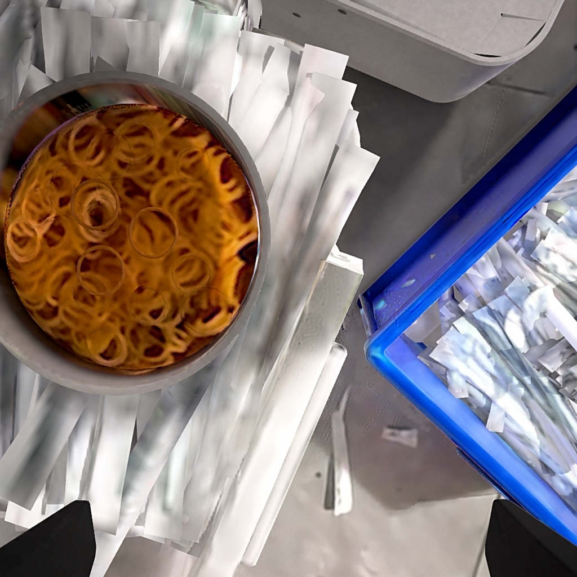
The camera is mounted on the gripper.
The real-world distance between the orange-brown ring at pixel (116, 196) and the surface at (75, 361) is approximately 75 millimetres.
Measured in 3D, the distance from the surface at (44, 136) to the surface at (566, 348) is 532 millimetres.
Taking depth into account, the surface at (378, 433) and the surface at (98, 347) are 599 millimetres apart.
distance from the surface at (538, 346) to the surface at (42, 238) is roughly 530 millimetres
The surface at (42, 238) has a depth from the camera of 227 millimetres.
The photo places the orange-brown ring at pixel (116, 196) at a depth of 217 millimetres.
